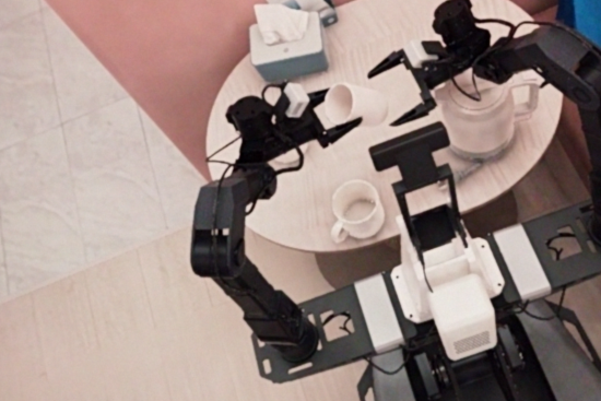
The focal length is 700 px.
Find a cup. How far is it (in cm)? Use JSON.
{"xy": [344, 108], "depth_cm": 129.3}
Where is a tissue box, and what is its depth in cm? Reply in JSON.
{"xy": [309, 61], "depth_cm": 156.6}
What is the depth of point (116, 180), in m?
2.543
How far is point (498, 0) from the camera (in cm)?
159.8
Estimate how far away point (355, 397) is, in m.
2.060
